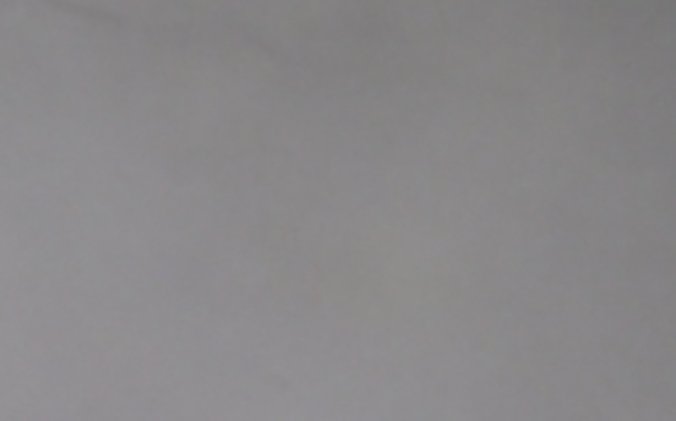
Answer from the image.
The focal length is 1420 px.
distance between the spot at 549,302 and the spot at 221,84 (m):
0.078
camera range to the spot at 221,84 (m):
0.249
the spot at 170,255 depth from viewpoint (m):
0.276
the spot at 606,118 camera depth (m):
0.248
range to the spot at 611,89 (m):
0.244
